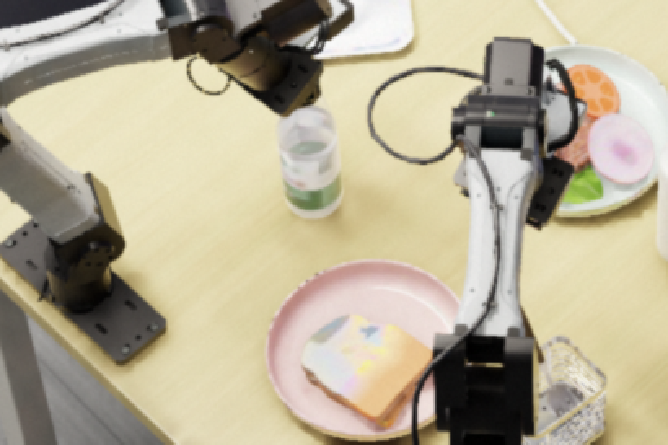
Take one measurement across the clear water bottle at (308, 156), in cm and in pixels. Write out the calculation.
Actual span ≈ 6.2 cm
Opposite edges: (278, 161), (338, 153)
Span in pixels = √((338 − 278)² + (161 − 153)²) = 61 px
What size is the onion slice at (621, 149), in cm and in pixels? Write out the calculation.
Actual span ≈ 7.0 cm
Opposite edges: (588, 149), (652, 149)
Span in pixels = 652 − 588 = 64 px
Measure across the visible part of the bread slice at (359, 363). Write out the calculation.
Actual span ≈ 9.6 cm
Opposite edges: (336, 397), (388, 324)
Span in pixels = √((388 − 336)² + (397 − 324)²) = 90 px
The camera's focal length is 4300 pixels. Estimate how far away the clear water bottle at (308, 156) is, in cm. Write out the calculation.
Depth = focal length × actual span ÷ span in pixels = 4300 × 6.2 ÷ 61 = 437.0 cm
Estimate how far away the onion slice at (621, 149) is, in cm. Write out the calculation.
Depth = focal length × actual span ÷ span in pixels = 4300 × 7.0 ÷ 64 = 470.3 cm
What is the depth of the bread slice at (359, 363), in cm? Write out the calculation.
Depth = focal length × actual span ÷ span in pixels = 4300 × 9.6 ÷ 90 = 458.7 cm
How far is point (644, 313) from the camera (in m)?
4.41
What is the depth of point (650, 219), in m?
4.47
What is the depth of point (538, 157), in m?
3.97
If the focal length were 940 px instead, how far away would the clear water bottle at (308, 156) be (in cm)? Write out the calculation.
Depth = focal length × actual span ÷ span in pixels = 940 × 6.2 ÷ 61 = 95.5 cm
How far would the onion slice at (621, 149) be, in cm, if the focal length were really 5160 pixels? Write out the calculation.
Depth = focal length × actual span ÷ span in pixels = 5160 × 7.0 ÷ 64 = 564.4 cm
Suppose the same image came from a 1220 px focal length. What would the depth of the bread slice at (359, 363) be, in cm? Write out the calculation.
Depth = focal length × actual span ÷ span in pixels = 1220 × 9.6 ÷ 90 = 130.1 cm
